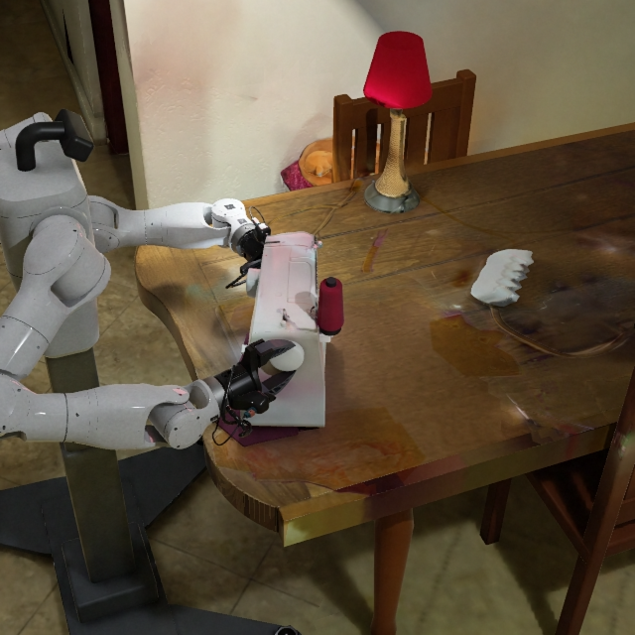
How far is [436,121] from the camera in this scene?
2.861 metres

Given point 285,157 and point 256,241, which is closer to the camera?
point 256,241

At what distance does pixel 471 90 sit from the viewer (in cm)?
283.4

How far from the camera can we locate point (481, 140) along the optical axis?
3651 mm

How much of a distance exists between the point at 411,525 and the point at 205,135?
5.037 ft

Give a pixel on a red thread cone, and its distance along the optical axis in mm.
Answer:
(330,317), 1879 mm

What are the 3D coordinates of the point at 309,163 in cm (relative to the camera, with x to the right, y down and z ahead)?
(-2.7, -49.1, 321.5)

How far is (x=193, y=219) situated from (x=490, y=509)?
117.9 cm

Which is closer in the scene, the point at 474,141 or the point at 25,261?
the point at 25,261

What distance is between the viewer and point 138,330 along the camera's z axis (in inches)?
140.47

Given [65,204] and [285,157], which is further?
[285,157]

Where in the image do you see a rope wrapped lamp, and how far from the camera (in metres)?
(405, 74), 2.432 metres

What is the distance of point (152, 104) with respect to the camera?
3.117m

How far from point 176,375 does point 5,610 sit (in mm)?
984

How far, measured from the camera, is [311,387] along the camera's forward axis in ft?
6.512

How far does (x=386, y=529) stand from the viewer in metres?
2.280

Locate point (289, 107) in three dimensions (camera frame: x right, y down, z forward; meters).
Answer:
(-0.092, -0.683, 3.293)

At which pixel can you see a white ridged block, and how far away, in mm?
(510,262), 2457 mm

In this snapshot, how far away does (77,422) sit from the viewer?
5.539 feet

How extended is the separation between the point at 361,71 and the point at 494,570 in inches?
63.79
